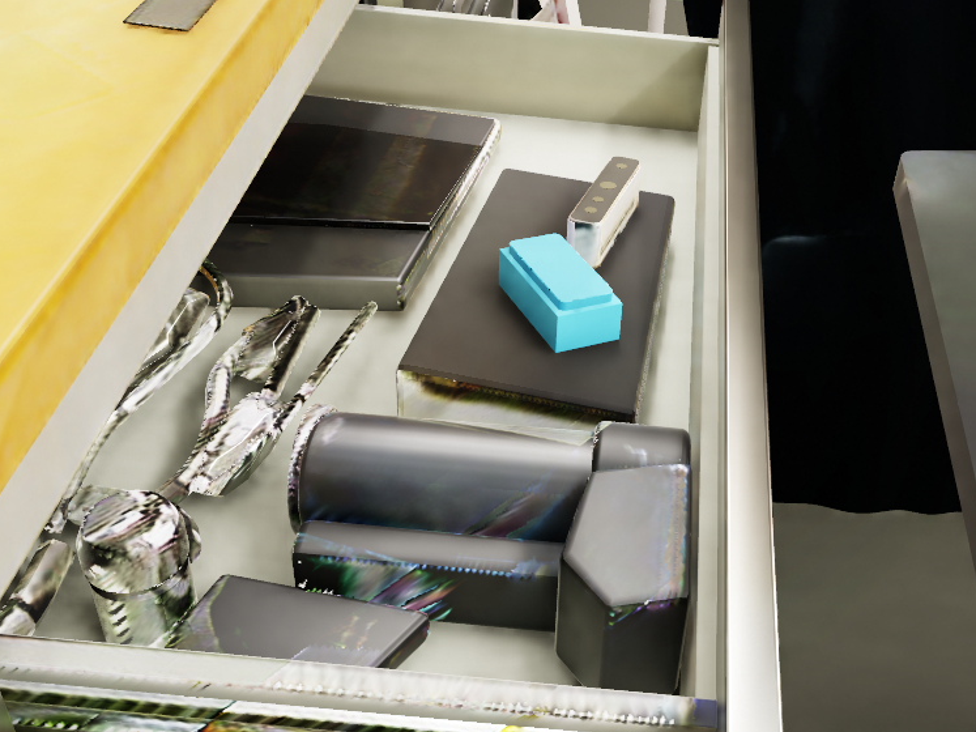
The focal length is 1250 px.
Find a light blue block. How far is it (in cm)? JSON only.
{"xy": [562, 282], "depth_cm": 54.9}
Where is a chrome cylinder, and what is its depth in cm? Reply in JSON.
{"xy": [127, 532], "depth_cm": 42.7}
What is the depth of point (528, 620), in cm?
46.8
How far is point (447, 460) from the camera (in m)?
0.47
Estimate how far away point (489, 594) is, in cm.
46.1
